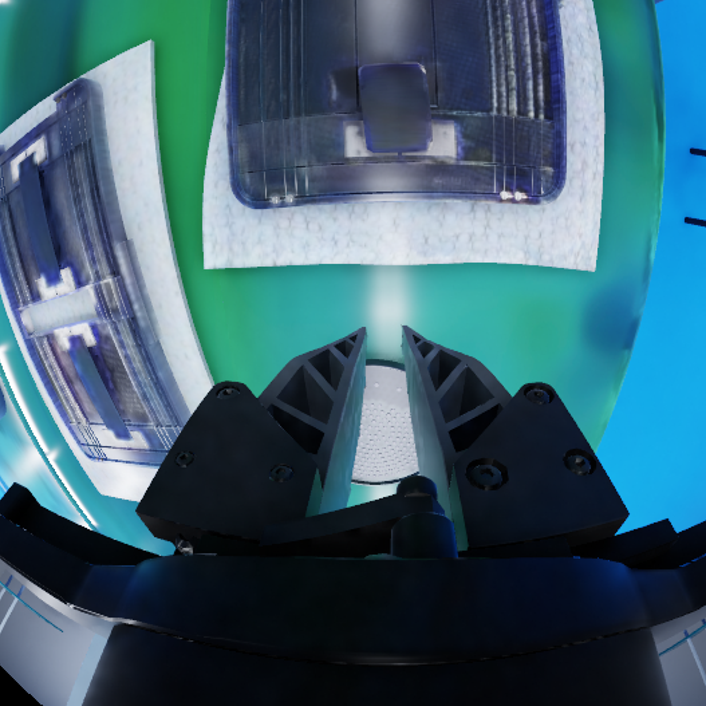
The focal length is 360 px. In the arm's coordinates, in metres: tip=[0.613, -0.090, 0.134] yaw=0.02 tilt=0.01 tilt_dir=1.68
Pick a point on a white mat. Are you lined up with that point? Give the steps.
White mat: at (144, 194)
Where the gripper would land: (384, 290)
Error right in the image ~ -0.133 m
Error up in the image ~ 0.061 m
Image right, in the arm's axes = (cos(yaw), sin(yaw)) = (cos(0.02), sin(0.02)) = (1.000, 0.020)
Image up, in the arm's axes = (-sin(yaw), cos(yaw)) = (-0.020, 1.000)
Move = error right * image right + error up * image up = -0.133 * (1.000, 0.020) + 0.061 * (-0.020, 1.000) = (-0.134, 0.058) m
New position = tip + move = (0.613, -0.090) + (-0.134, 0.058) = (0.479, -0.032) m
Distance to move = sqrt((-0.134)**2 + 0.058**2) = 0.146 m
Lined up (within 0.02 m)? 0.146 >= 0.02, so no
